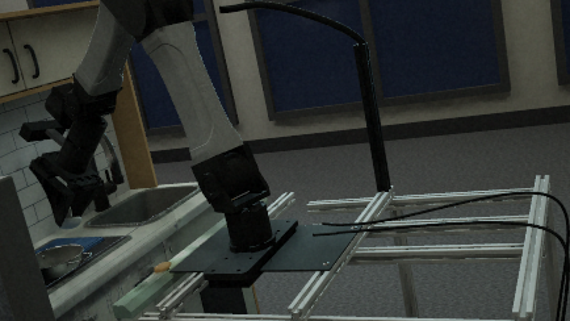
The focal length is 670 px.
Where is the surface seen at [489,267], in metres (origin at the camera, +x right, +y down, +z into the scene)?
(0.685, 0.360, 2.290)

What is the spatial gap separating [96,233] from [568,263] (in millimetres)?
849

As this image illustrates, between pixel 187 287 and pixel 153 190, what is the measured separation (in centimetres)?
62.8

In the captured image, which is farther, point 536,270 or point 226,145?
point 226,145

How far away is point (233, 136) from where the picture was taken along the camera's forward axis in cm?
96.8

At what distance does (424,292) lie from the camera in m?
2.200

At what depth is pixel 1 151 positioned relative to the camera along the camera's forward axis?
1.248m

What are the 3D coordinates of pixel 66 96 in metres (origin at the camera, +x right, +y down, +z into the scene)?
(-0.386, -0.112, 1.176)

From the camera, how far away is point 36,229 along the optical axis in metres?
1.309

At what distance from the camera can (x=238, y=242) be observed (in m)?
0.964

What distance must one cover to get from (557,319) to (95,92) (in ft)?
2.600

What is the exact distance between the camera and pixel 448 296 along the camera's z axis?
7.034 feet

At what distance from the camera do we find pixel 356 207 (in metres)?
1.233

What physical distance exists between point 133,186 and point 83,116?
45.6cm

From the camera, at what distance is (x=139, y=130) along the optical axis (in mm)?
1531

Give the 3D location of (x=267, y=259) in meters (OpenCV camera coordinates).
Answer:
(-0.026, 0.142, 0.960)

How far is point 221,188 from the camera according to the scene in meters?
0.939

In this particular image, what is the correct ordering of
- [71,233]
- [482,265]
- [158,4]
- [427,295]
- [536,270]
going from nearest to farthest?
[536,270]
[158,4]
[71,233]
[427,295]
[482,265]

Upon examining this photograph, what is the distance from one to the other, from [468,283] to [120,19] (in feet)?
5.293

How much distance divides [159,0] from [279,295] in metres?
1.619

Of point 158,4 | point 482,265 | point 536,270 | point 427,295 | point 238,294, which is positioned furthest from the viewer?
point 482,265
